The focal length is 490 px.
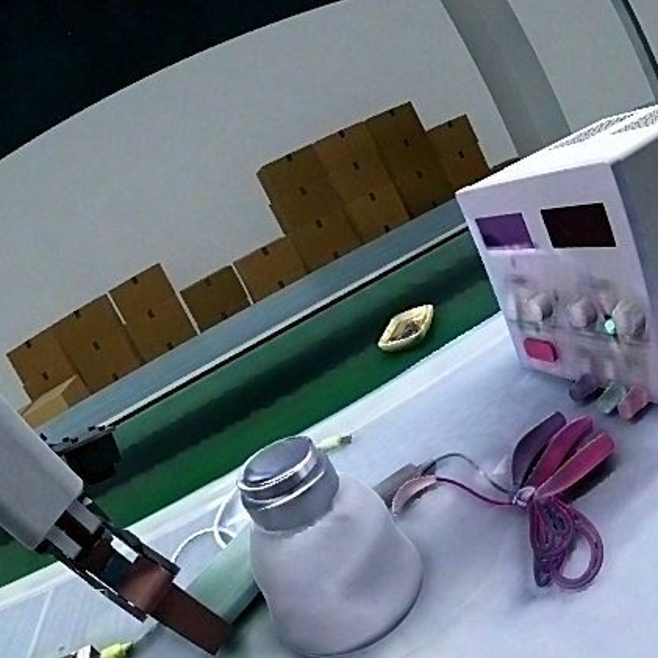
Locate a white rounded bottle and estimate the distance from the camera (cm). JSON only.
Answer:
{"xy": [329, 555], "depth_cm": 20.3}

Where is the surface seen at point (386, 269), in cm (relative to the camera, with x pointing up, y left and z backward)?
(11.8, -11.6, -97.8)

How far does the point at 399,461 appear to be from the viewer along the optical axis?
348 mm

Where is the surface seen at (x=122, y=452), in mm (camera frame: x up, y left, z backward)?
(-192, 317, -700)

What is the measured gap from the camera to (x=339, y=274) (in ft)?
3.858

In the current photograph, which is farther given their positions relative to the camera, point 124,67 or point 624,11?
point 624,11

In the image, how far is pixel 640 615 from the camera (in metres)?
0.151

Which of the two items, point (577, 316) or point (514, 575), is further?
point (577, 316)

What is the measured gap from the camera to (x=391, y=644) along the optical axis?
7.89 inches

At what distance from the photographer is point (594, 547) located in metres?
0.191

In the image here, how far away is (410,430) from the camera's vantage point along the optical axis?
0.382 m

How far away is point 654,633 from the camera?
0.457 ft

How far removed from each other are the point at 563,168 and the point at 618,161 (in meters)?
0.034

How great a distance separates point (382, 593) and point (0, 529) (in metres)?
0.692

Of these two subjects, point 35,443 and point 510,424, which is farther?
point 510,424

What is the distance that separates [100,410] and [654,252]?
1082 mm

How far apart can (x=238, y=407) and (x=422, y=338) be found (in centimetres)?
26.8

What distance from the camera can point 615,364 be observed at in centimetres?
27.4
